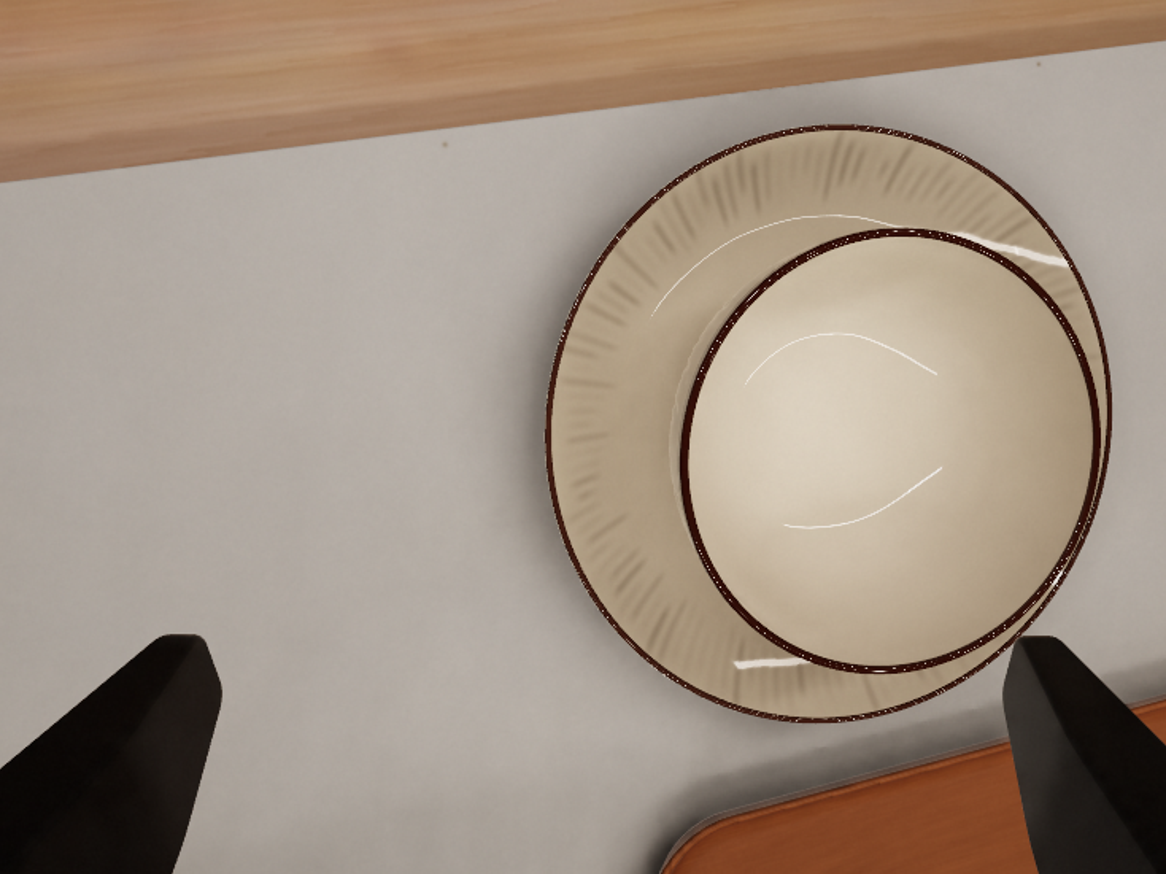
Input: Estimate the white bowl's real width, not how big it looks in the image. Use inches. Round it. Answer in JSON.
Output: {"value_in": 5}
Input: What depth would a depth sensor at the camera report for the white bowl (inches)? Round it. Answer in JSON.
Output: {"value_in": 12}
